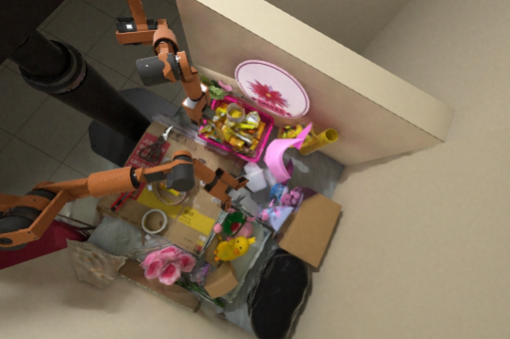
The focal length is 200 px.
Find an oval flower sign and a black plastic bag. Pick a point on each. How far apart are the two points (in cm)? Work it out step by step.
Oval flower sign: at (266, 84), depth ≈ 69.9 cm
Black plastic bag: at (270, 304), depth ≈ 66.9 cm
Gap in the image plane ≈ 73.2 cm
Depth gap = 69.9 − 66.9 = 3.0 cm
Total distance = √(gap in the image plane² + depth gap²) = √(73.2² + 3.0²) = 73.3 cm
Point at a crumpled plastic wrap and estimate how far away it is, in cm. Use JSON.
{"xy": [92, 266], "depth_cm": 66.8}
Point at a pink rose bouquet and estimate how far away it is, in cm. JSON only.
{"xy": [167, 268], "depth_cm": 76.5}
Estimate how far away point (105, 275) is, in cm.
67.1
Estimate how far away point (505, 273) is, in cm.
31.8
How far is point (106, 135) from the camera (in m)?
1.176
